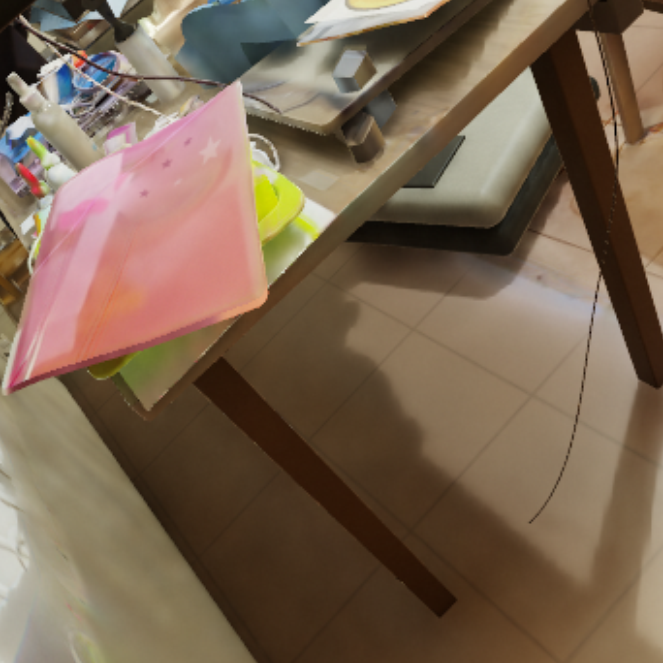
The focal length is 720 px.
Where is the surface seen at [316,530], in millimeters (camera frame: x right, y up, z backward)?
(-28, -364, -1314)

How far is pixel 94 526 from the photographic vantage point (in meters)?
1.10

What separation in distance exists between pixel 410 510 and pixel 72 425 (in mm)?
828

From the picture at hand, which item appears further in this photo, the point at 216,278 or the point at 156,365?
the point at 156,365

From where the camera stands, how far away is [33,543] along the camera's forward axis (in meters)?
0.83

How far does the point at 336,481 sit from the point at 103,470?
815 mm

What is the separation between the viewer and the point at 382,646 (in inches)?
44.18

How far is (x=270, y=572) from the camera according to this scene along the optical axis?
1.30 metres

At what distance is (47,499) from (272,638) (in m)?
0.46

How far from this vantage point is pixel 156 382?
58.0 cm

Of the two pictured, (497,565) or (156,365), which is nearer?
(156,365)

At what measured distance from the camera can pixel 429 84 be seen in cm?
66.5

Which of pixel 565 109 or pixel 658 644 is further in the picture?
pixel 658 644

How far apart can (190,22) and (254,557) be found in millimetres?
936

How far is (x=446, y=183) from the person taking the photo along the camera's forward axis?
1.45 meters

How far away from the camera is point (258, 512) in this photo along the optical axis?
4.605ft

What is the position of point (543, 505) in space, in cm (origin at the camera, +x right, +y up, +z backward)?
(33.1, -27.2, -114.5)
